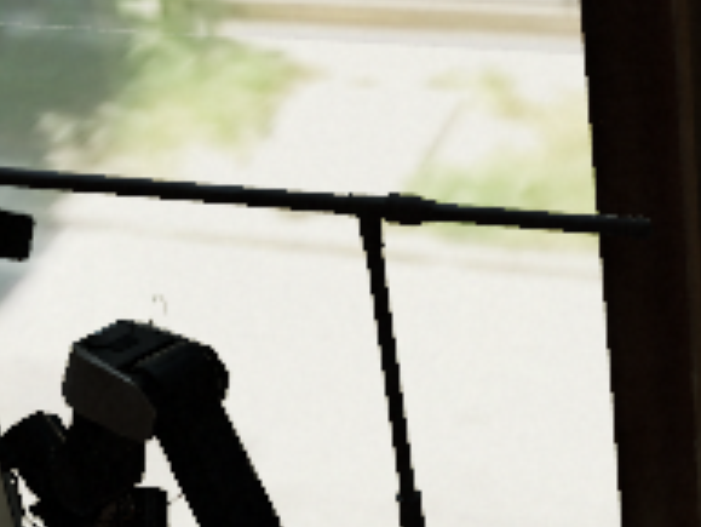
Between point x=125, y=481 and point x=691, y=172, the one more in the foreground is point x=125, y=481.
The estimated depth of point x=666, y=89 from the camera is 8 feet.
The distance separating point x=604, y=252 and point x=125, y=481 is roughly 2 feet.
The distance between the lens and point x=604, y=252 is 8 feet.
